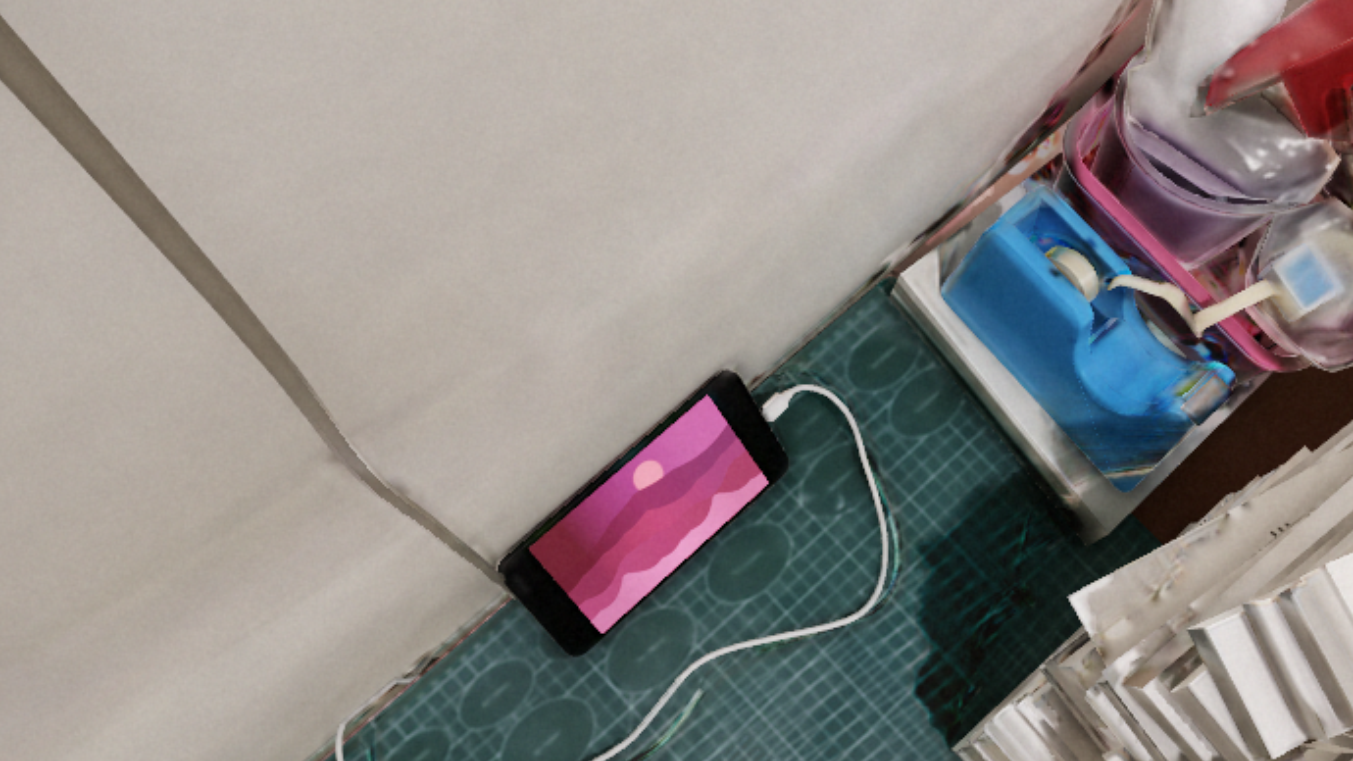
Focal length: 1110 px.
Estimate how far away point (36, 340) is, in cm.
21.4
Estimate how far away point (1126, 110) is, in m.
0.58
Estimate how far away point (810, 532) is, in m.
0.64
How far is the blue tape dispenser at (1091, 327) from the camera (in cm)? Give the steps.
Real size ~ 14.9 cm
Edges: (994, 222), (1190, 434)
Apparent size = sqrt((1190 - 994)**2 + (434 - 222)**2) = 289 px
Depth = focal length * real size / apparent size = 1110 * 14.9 / 289 = 57.2 cm
